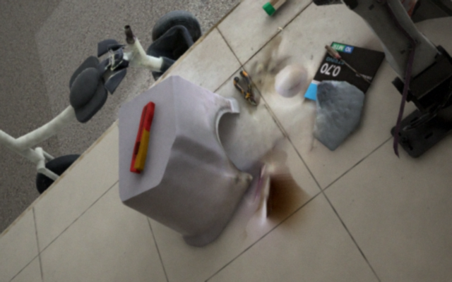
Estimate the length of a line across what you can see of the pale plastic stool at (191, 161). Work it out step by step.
True size ≈ 30.5 cm
Edge pixels: (118, 122), (245, 190)
Apparent size = sqrt((245 - 118)^2 + (190 - 122)^2) = 144 px
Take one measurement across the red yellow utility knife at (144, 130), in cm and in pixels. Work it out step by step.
True size ≈ 15.1 cm
Edge pixels: (136, 173), (150, 101)
Apparent size = sqrt((150 - 136)^2 + (173 - 101)^2) = 73 px
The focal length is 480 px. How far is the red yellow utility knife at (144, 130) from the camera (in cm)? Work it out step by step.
Depth = focal length * true size / apparent size = 480 * 15.1 / 73 = 99.3 cm
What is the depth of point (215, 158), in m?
0.979
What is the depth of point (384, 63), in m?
0.930
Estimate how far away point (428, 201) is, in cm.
78.8
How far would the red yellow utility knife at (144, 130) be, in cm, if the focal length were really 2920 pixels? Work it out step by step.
Depth = focal length * true size / apparent size = 2920 * 15.1 / 73 = 604.0 cm
